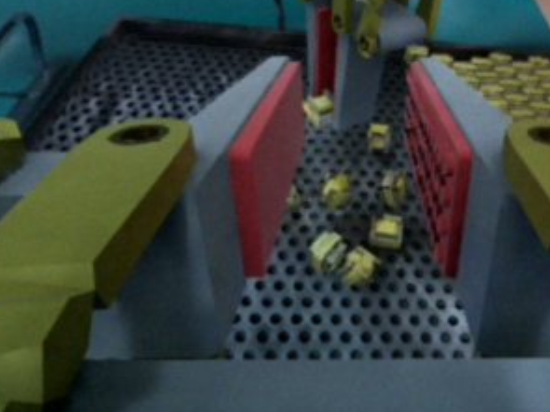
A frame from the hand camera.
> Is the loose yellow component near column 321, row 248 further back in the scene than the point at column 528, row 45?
No.
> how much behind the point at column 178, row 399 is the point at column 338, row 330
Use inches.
7.4 inches.
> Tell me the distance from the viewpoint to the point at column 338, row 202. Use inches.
9.9 inches.
